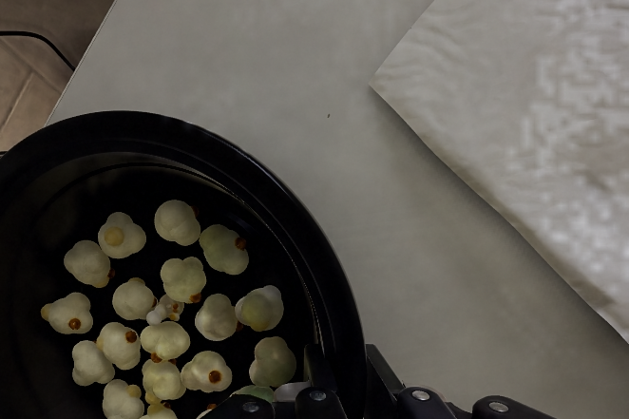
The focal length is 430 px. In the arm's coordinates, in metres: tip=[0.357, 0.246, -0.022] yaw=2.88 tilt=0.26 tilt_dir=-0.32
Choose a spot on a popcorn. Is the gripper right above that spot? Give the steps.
Popcorn: at (121, 245)
Spot straight below the gripper: (346, 322)
Offset right in the picture ~ -0.099 m
Offset up in the picture ~ 0.040 m
Picture right, in the arm's axes = (cos(yaw), sin(yaw)) = (cos(2.88), sin(2.88)) = (-0.966, 0.259)
Picture up, in the arm's axes = (-sin(yaw), cos(yaw)) = (-0.259, -0.966)
Move = offset right * picture right + offset up * picture up = -0.099 * (-0.966, 0.259) + 0.040 * (-0.259, -0.966) = (0.085, -0.064) m
Target = tip + move = (0.357, 0.246) + (0.085, -0.064) = (0.442, 0.182) m
Length of the move = sqrt(0.085**2 + (-0.064)**2) = 0.106 m
Lined up (within 0.02 m)? 0.106 >= 0.02, so no
